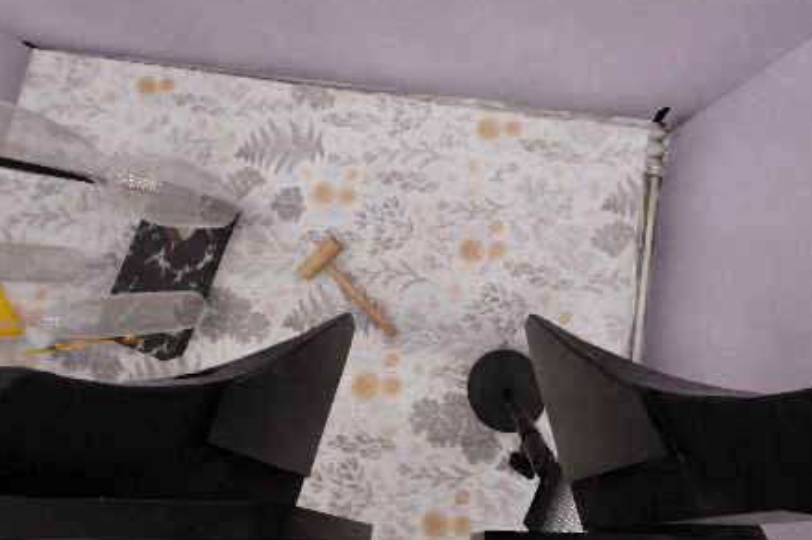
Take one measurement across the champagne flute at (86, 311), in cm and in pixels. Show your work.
Actual size ≈ 4.0 cm
Endpoints: (85, 297), (88, 338)
Size in the image = √((88 - 85)² + (338 - 297)²) = 41 px
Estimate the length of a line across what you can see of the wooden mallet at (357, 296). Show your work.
Actual size ≈ 17.5 cm
Endpoints: (314, 253), (395, 334)
Size in the image = √((395 - 314)² + (334 - 253)²) = 115 px
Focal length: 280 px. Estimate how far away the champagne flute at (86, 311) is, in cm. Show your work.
Distance = focal length × actual size / size in the image = 280 × 4.0 / 41 = 27.3 cm
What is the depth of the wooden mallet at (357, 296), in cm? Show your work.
Distance = focal length × actual size / size in the image = 280 × 17.5 / 115 = 42.6 cm
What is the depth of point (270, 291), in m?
0.459
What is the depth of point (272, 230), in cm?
46.8
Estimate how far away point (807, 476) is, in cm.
3.8
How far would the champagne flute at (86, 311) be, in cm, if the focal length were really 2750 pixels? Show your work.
Distance = focal length × actual size / size in the image = 2750 × 4.0 / 41 = 268.3 cm
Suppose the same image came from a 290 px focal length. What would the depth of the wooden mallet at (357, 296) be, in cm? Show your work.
Distance = focal length × actual size / size in the image = 290 × 17.5 / 115 = 44.1 cm
